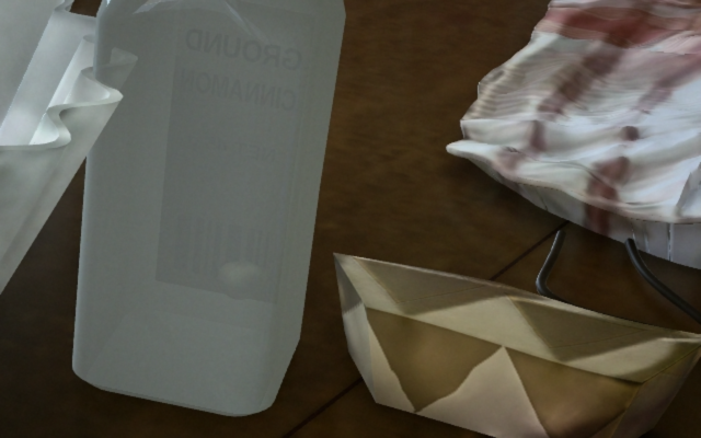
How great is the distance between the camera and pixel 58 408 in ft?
1.043

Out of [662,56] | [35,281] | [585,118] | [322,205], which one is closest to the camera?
[35,281]

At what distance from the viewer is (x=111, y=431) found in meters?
0.312

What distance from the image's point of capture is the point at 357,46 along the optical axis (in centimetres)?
56.8

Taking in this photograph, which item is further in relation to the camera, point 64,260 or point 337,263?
point 64,260

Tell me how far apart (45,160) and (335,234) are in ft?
0.489

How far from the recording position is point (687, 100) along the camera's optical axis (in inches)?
20.60

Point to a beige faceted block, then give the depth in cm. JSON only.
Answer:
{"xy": [441, 373], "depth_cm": 32.6}

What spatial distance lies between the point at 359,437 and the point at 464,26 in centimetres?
31.4

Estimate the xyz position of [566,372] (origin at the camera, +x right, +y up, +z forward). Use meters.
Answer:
(0.044, -0.031, 0.315)

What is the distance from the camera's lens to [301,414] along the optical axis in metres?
0.327

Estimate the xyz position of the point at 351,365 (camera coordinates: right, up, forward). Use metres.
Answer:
(0.000, -0.033, 0.349)

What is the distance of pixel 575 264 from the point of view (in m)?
0.414

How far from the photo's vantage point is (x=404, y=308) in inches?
12.86

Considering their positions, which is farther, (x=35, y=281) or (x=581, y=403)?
(x=35, y=281)

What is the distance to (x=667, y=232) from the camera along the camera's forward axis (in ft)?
1.363

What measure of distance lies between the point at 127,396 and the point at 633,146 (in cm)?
18.9

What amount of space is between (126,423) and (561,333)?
0.092 metres
